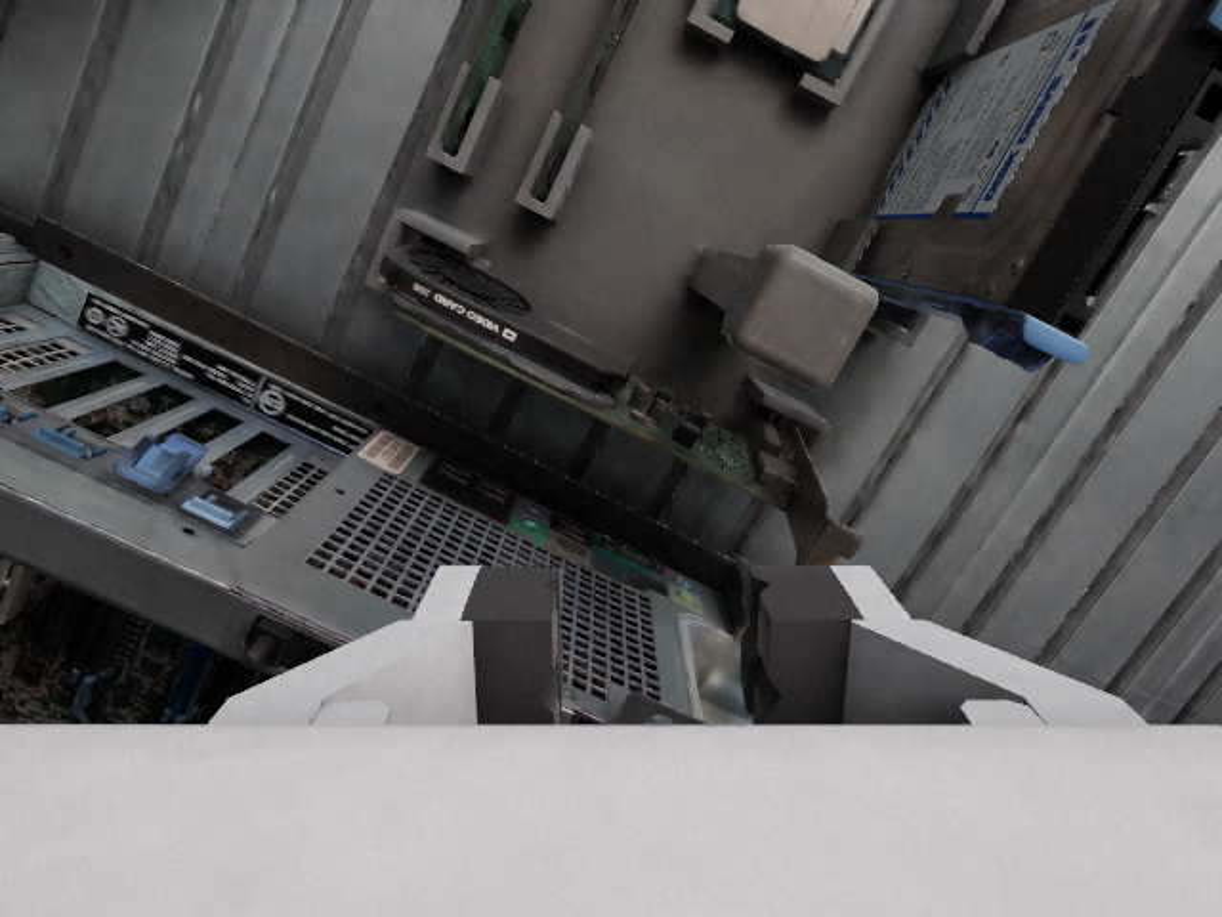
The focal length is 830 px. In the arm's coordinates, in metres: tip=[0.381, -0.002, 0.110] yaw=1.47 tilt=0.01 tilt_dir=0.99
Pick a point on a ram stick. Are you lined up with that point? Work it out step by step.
Ram stick: pixel (617, 20)
Where the gripper would land: (621, 364)
Offset right in the picture: about -0.002 m
Offset up in the picture: about 0.117 m
Picture right, in the arm's axes = (cos(yaw), sin(yaw)) = (cos(1.47), sin(1.47)) = (0.101, 0.995)
Picture up, in the arm's axes = (-sin(yaw), cos(yaw)) = (-0.995, 0.101)
Move = offset right * picture right + offset up * picture up = -0.002 * (0.101, 0.995) + 0.117 * (-0.995, 0.101) = (-0.117, 0.010) m
Goal = tip + move = (0.381, -0.002) + (-0.117, 0.010) = (0.264, 0.008) m
Distance to move = sqrt((-0.117)^2 + 0.010^2) = 0.117 m
Lined up (within 0.02 m)? 0.117 >= 0.02, so no
